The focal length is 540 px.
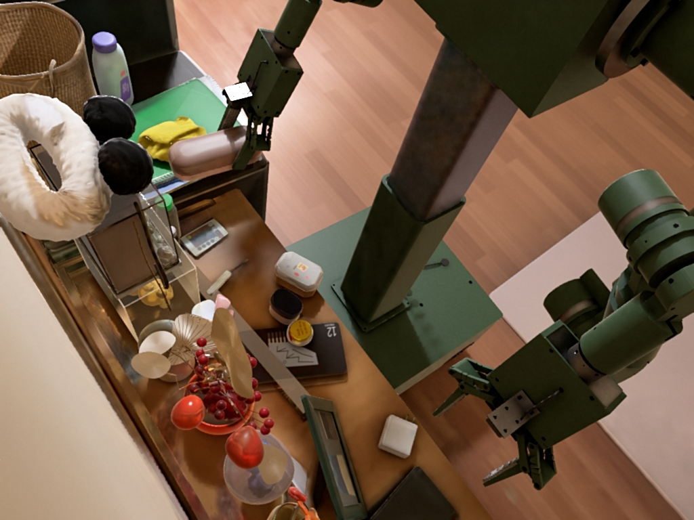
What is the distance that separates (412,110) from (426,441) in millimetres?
1878

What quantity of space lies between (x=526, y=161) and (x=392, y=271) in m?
1.482

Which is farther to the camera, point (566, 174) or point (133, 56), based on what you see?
point (566, 174)

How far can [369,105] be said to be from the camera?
2.495 m

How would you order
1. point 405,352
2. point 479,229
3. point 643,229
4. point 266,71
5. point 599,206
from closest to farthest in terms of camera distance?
point 643,229 < point 599,206 < point 266,71 < point 405,352 < point 479,229

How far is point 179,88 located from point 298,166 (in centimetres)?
111.8

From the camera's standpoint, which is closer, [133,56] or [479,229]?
[133,56]

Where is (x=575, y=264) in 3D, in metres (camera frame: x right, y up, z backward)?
(0.947, -0.018, -2.241)

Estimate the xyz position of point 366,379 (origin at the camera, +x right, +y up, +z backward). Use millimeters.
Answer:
(36, -222, -1002)

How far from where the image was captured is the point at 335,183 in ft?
7.338

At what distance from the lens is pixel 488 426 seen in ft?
6.056

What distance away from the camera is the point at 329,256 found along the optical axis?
168.2cm

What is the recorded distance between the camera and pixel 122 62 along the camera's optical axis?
1055 millimetres

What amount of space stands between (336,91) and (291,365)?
71.45 inches

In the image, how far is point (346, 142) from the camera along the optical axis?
2.360 meters

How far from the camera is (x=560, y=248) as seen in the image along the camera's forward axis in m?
2.269

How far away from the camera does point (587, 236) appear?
2.327 meters
